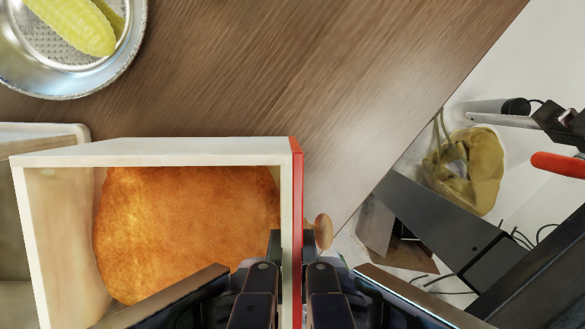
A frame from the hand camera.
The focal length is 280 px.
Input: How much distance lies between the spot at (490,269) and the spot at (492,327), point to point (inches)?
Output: ~12.4 inches
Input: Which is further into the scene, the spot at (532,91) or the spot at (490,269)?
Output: It's the spot at (532,91).
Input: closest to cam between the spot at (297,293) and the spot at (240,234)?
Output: It looks like the spot at (297,293) is nearer.
